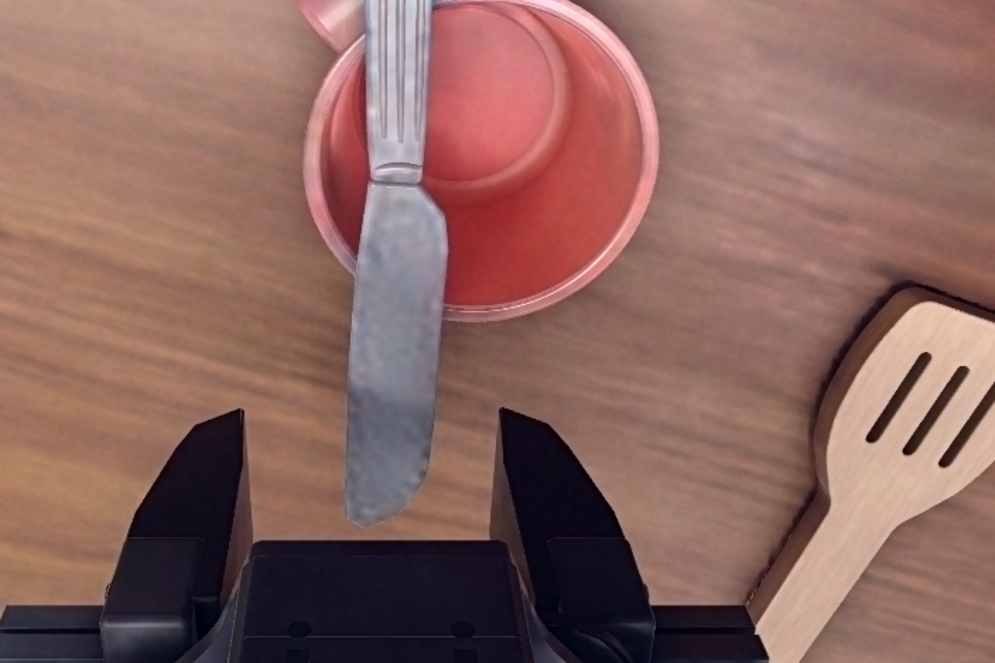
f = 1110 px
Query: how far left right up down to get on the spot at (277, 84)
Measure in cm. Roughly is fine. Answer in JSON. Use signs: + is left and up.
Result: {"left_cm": 2, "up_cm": 5}
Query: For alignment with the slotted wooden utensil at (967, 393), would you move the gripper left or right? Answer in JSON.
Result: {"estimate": "right"}
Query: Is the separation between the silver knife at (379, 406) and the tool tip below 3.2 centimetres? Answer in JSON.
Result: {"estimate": true}
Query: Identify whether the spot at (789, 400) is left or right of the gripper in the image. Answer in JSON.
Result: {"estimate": "right"}
